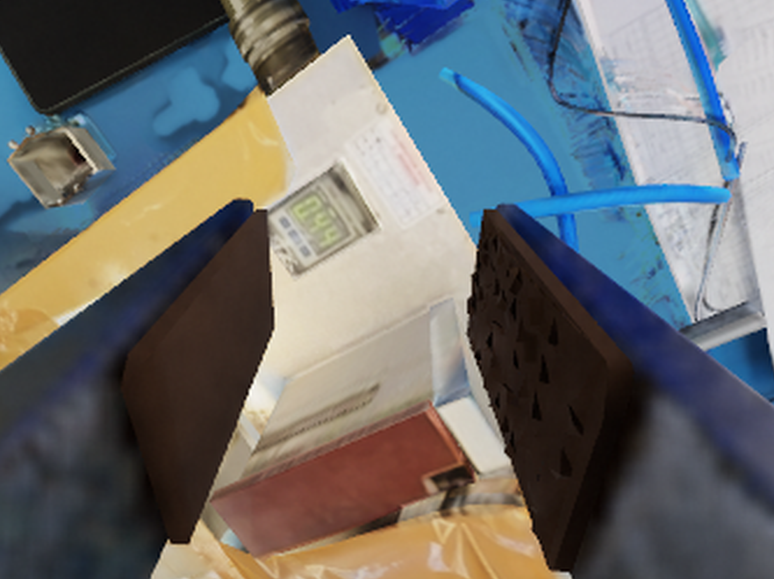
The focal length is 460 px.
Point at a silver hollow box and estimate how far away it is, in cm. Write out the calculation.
Location: (59, 163)
Opposite edges: (27, 186), (91, 137)
Size in the image = √((91 - 27)² + (186 - 137)²) = 81 px
Real size ≈ 5.6 cm
Distance from the camera = focal length · real size / size in the image = 460 · 5.6 / 81 = 31.8 cm
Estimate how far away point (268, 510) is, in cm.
15.3
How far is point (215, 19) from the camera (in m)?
0.315
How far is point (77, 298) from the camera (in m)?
0.227
